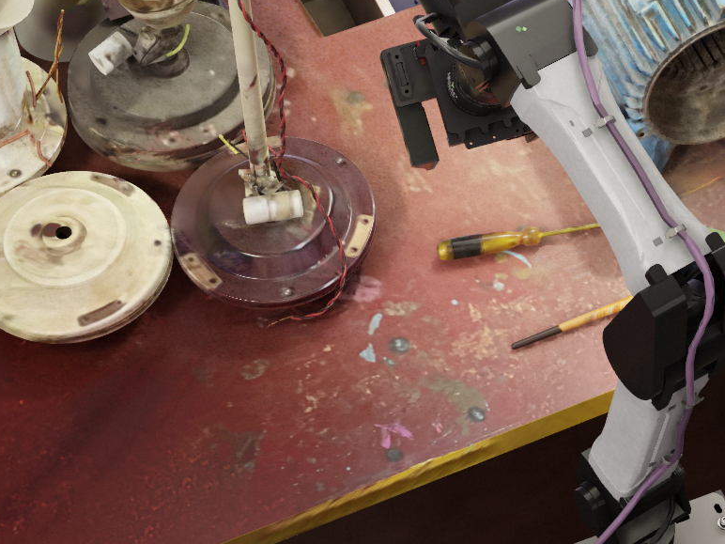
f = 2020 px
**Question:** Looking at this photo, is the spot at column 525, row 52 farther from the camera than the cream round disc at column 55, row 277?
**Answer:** Nope.

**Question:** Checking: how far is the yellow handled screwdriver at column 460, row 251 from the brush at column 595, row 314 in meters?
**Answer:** The 3D distance between the yellow handled screwdriver at column 460, row 251 and the brush at column 595, row 314 comes to 0.15 m.

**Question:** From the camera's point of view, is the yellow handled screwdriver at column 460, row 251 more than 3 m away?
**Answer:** Nope.

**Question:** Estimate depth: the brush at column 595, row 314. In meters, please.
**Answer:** Seen from the camera, the brush at column 595, row 314 lies at a depth of 1.99 m.

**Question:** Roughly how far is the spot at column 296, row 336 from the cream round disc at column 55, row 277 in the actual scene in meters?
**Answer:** The spot at column 296, row 336 and the cream round disc at column 55, row 277 sit about 0.24 m from each other.

